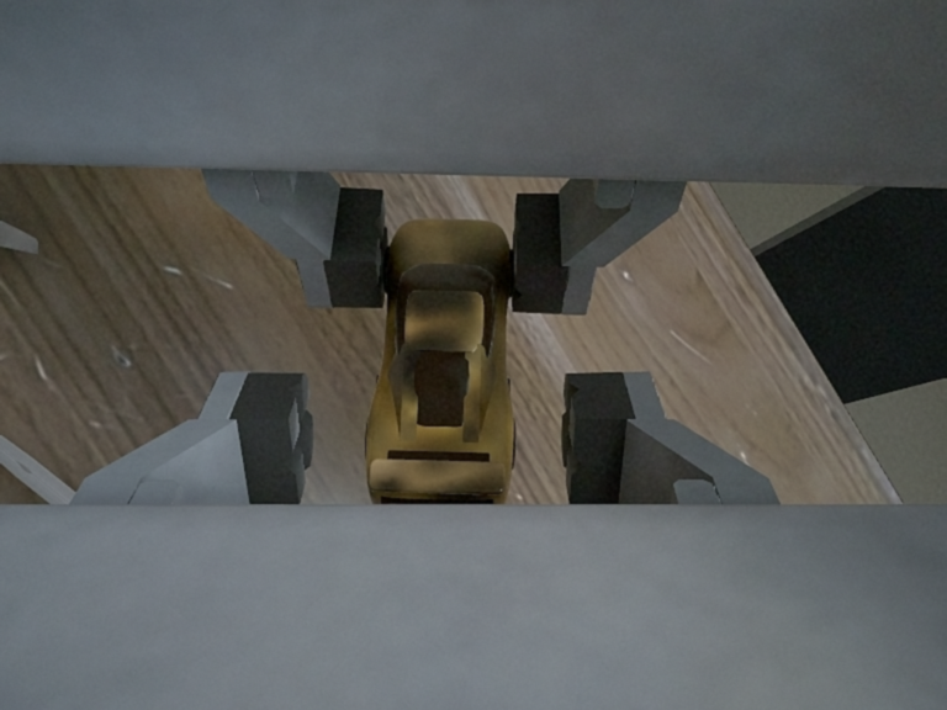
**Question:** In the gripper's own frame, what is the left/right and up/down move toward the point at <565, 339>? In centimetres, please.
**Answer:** Right 4.3 cm, then down 8.5 cm.

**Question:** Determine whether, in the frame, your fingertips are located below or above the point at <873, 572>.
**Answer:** Above.

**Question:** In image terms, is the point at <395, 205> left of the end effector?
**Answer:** Yes.

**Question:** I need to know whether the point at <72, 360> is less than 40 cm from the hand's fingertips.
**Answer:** Yes.

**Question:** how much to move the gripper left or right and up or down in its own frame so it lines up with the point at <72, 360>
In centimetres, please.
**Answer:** Left 12.4 cm, then down 5.9 cm.

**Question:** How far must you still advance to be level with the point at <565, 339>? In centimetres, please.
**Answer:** Roughly 17.7 cm.

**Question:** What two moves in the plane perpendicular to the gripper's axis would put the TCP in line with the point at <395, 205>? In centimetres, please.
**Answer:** Left 2.4 cm, then down 3.5 cm.

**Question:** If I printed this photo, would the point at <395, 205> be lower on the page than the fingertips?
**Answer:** No.

